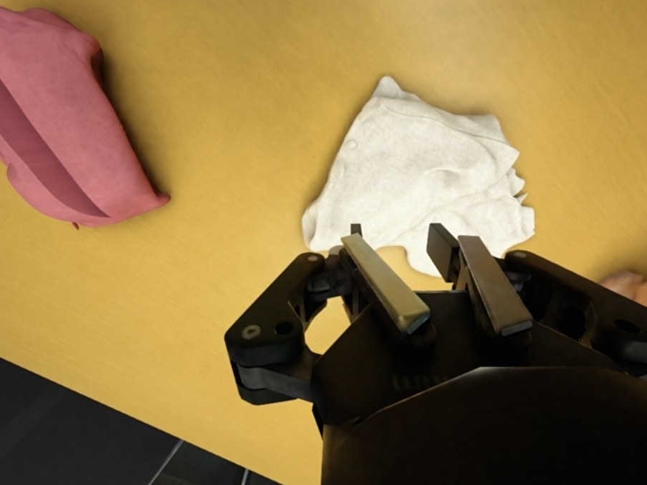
As the crow flies, the pink cloth near x=55, y=70 to the point at x=477, y=0 is 0.36 metres.
The depth of the pink cloth near x=55, y=70 is 0.21 metres.
From the viewpoint of this photo, the point at x=190, y=139 is 0.28 metres away.
The camera is separated from the point at x=477, y=0 by 0.21 metres.
The point at x=164, y=141 lies at roughly 0.28 metres from the camera.
Seen from the camera, the point at x=538, y=356 lies at a depth of 0.07 metres.
Of the point at x=168, y=196 and the point at x=249, y=441, the camera is farther from the point at x=249, y=441.
